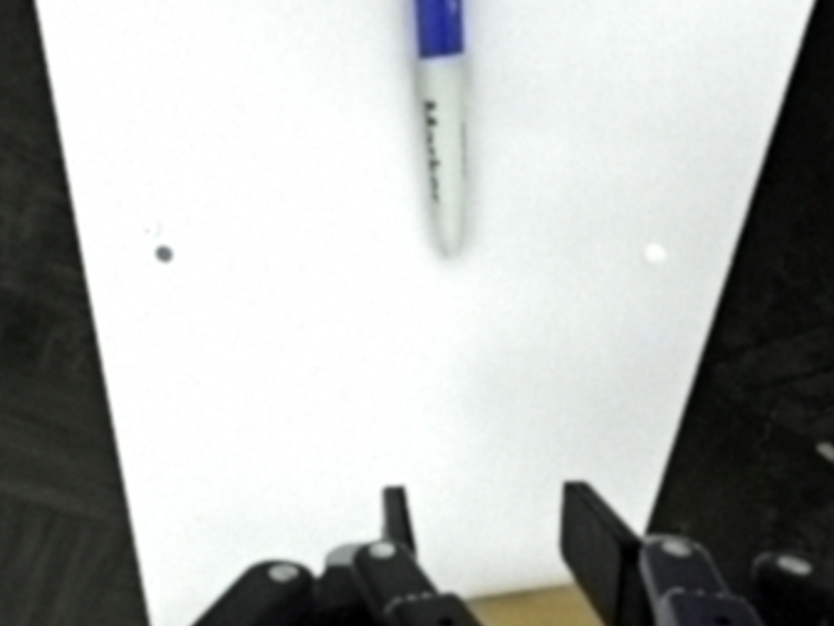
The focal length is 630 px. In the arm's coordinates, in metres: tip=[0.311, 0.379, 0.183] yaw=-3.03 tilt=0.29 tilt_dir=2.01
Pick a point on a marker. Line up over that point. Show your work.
Marker: pixel (446, 122)
Where the gripper would land: (397, 309)
Gap right in the image ≈ 0.014 m
Gap up in the image ≈ 0.083 m
Image right, in the arm's axes = (cos(yaw), sin(yaw)) = (cos(-3.03), sin(-3.03)) = (-0.994, -0.111)
Image up, in the arm's axes = (-sin(yaw), cos(yaw)) = (0.111, -0.994)
Move = gap right × image right + gap up × image up = 0.014 × (-0.994, -0.111) + 0.083 × (0.111, -0.994) = (-0.005, -0.084) m
Goal = tip + move = (0.311, 0.379) + (-0.005, -0.084) = (0.306, 0.295) m
Distance to move = √((-0.005)² + (-0.084)²) = 0.084 m
Lined up already (within 0.02 m)? 0.084 ≥ 0.02, so no
